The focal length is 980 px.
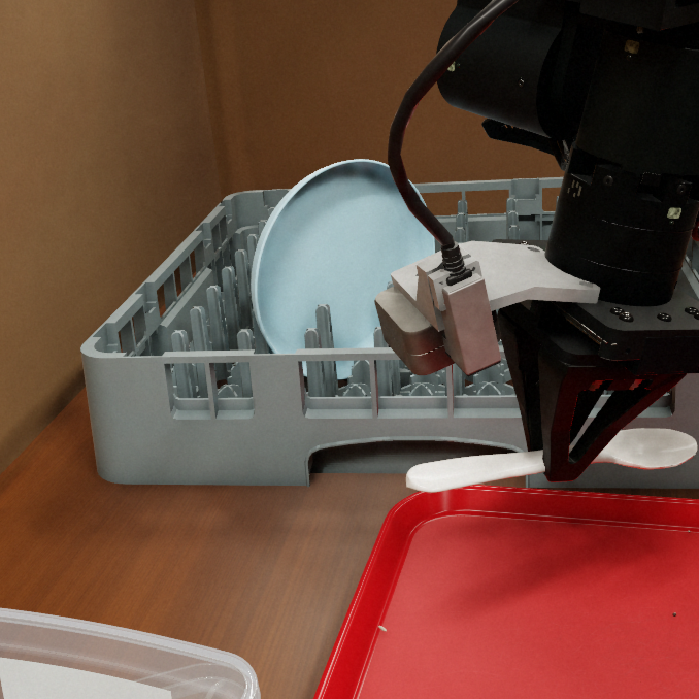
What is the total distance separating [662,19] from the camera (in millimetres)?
348

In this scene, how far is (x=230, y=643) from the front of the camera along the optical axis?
558 mm

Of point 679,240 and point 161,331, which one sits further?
point 161,331

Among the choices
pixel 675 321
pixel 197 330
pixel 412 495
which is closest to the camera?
pixel 675 321

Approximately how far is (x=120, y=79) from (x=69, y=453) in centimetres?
41.1

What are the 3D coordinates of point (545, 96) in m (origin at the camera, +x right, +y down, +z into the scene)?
(0.083, -0.108, 0.418)

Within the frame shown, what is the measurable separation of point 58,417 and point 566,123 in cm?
56.3

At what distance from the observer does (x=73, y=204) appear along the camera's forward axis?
886 millimetres

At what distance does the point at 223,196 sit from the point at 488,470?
36.22 inches

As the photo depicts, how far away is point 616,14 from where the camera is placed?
36.0cm

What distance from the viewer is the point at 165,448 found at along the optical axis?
0.718 metres

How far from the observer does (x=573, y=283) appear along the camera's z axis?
16.00 inches

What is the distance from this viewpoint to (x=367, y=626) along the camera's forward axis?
549mm

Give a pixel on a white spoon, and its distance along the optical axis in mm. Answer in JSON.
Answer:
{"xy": [484, 469], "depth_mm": 455}

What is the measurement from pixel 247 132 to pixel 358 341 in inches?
20.19

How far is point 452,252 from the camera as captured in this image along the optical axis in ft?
1.203

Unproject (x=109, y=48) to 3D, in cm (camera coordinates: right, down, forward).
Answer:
(-23.8, -29.8, 96.6)

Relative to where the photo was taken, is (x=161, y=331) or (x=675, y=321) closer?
(x=675, y=321)
